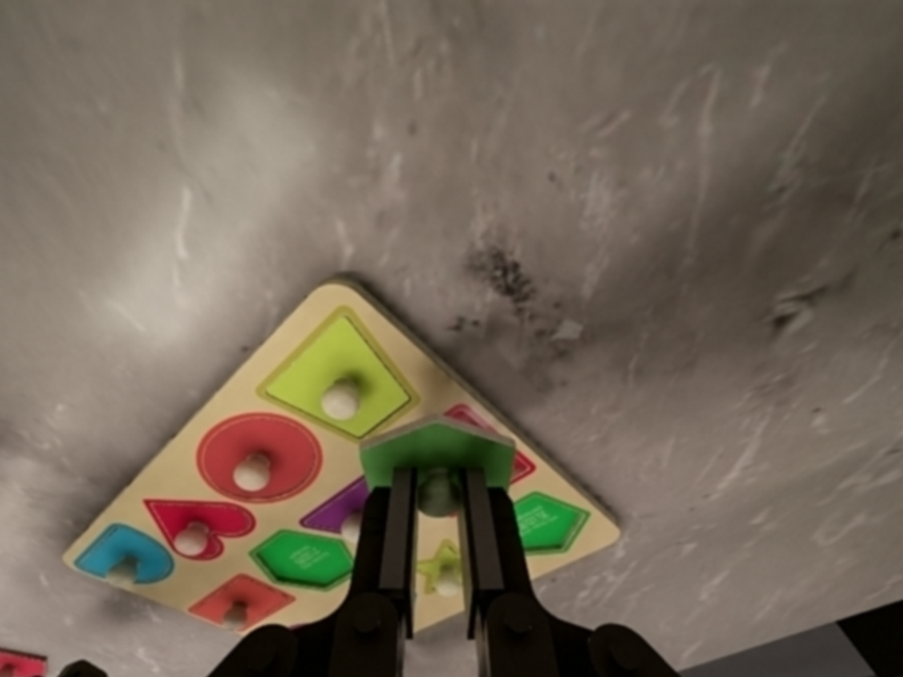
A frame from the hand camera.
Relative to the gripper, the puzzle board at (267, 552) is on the left.
